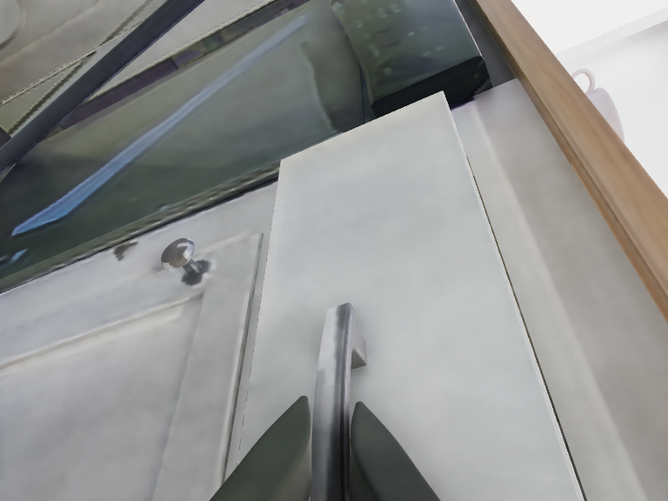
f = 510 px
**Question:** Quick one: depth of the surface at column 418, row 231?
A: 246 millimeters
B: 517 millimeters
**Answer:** A: 246 millimeters

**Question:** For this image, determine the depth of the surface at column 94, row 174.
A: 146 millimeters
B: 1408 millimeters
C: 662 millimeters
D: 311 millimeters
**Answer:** C: 662 millimeters

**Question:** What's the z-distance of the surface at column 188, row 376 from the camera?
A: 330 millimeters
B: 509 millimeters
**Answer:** A: 330 millimeters

